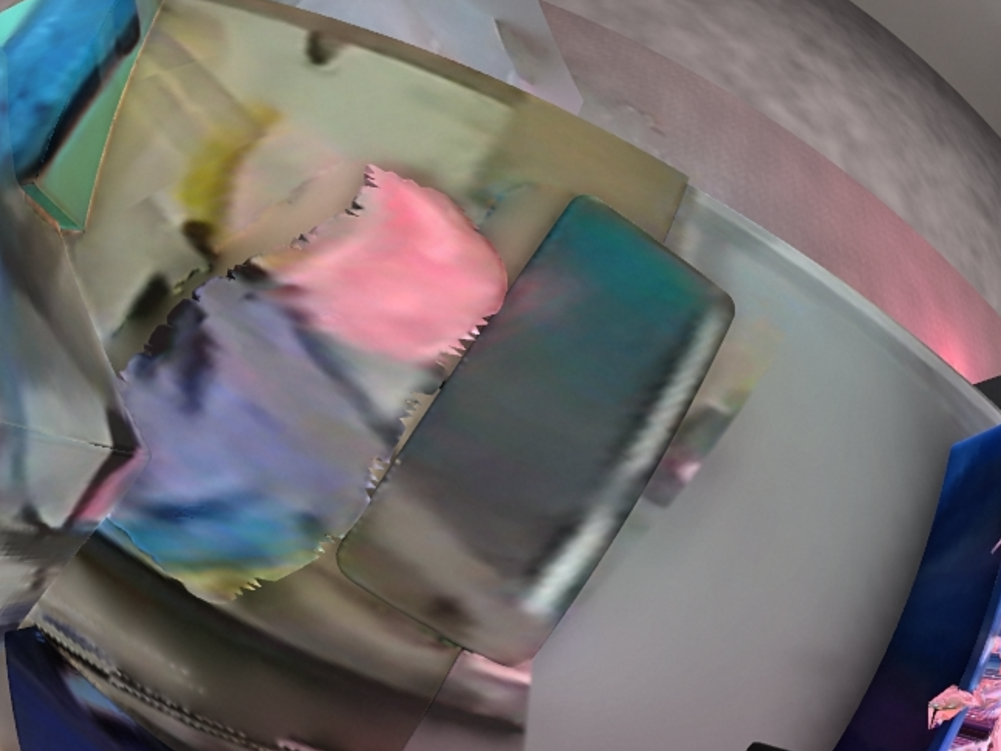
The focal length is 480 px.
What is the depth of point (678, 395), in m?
0.162
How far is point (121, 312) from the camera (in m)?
0.144
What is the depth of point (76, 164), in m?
0.138
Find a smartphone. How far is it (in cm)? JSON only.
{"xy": [469, 562], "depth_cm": 13.3}
